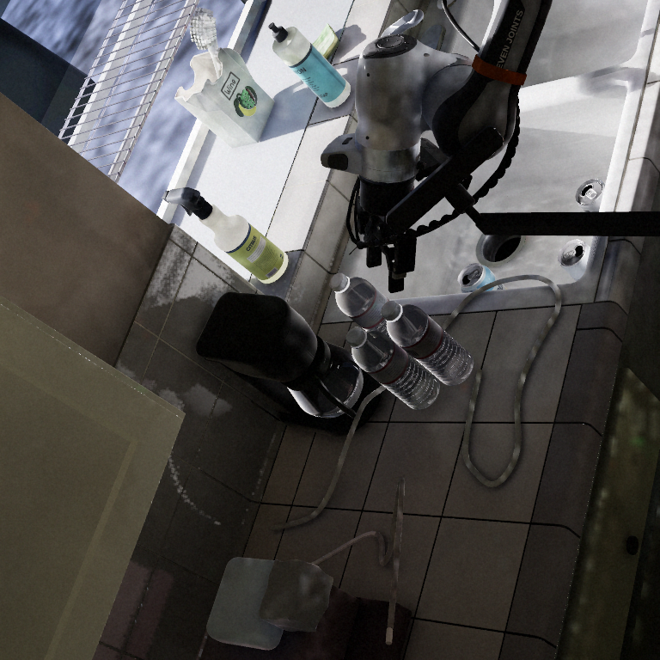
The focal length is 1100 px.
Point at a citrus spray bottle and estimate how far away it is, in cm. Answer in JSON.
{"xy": [232, 239], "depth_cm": 193.4}
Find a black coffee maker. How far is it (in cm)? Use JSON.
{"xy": [251, 330], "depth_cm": 172.3}
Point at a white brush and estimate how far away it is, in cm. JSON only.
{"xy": [204, 35], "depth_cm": 216.2}
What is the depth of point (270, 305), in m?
1.725
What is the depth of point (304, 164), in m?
2.152
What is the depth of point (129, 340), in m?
1.716
